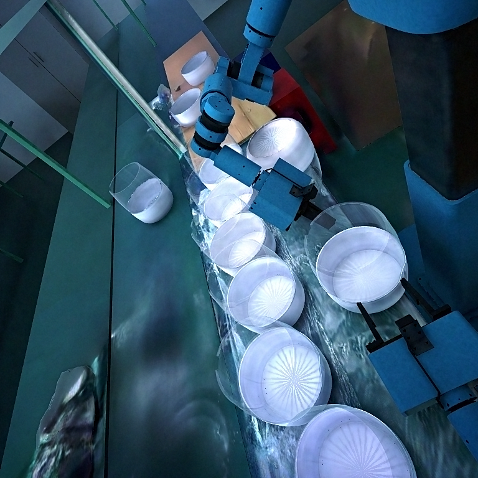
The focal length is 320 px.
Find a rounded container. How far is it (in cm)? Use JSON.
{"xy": [349, 238], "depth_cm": 67.7}
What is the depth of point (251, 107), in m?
1.240
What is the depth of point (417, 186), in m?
0.630
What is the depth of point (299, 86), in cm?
167.7
